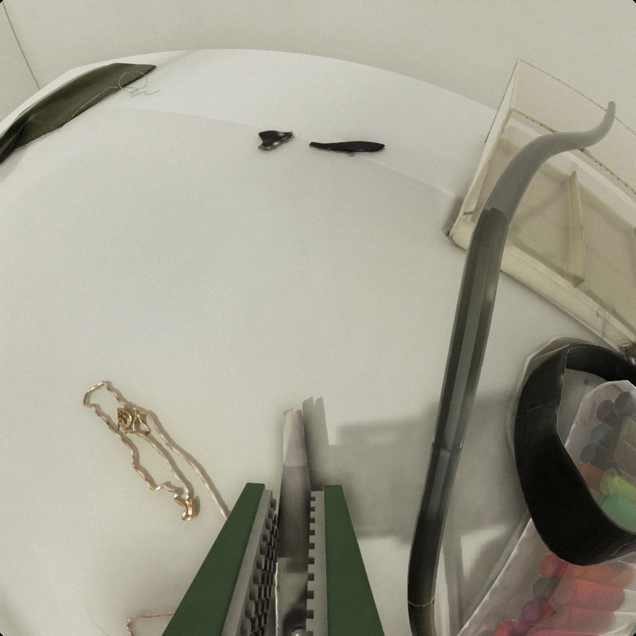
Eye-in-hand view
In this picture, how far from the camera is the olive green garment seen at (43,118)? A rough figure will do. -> 0.20 m
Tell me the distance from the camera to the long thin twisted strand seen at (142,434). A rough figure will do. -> 0.09 m
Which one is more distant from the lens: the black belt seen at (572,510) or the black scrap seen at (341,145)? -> the black scrap
